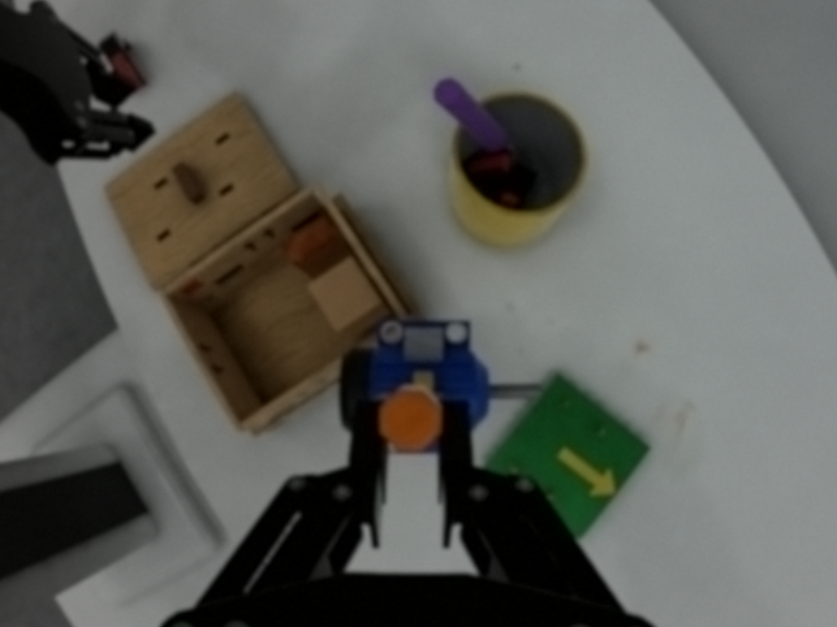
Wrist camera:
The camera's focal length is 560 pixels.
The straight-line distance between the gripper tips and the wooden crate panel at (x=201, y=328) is 8.3 inches.
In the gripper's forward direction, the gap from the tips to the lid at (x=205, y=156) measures 10.3 inches.
